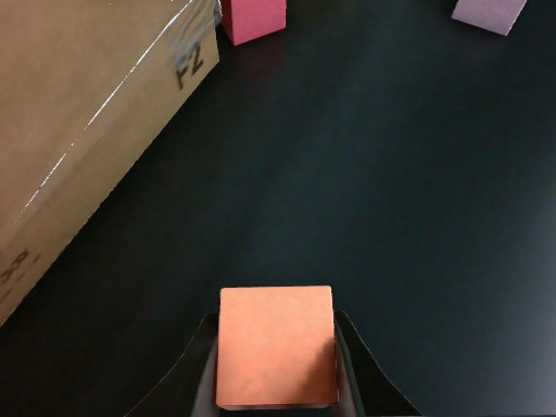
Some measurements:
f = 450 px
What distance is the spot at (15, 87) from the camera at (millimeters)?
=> 137
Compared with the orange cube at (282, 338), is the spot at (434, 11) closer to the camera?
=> no
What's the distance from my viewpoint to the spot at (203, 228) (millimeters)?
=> 217
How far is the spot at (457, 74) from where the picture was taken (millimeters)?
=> 262
